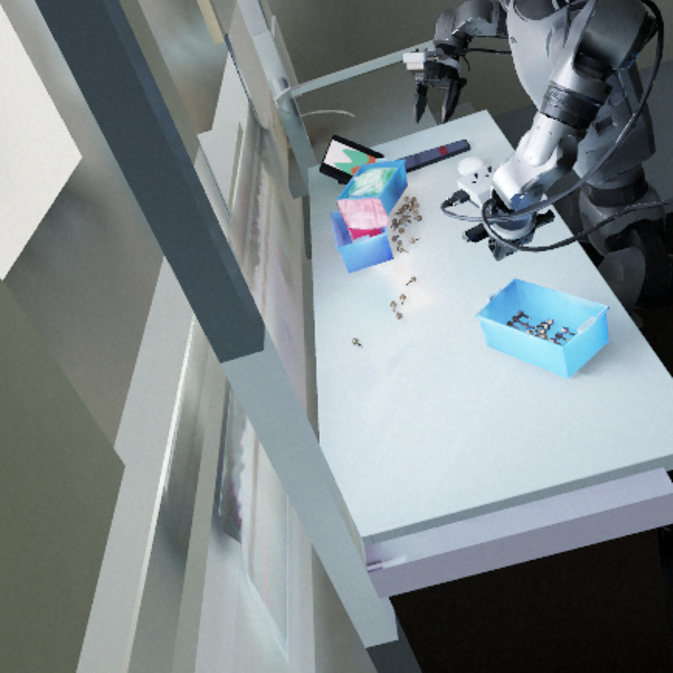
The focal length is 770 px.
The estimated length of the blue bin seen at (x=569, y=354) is 6 inches.
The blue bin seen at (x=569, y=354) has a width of 4 inches.
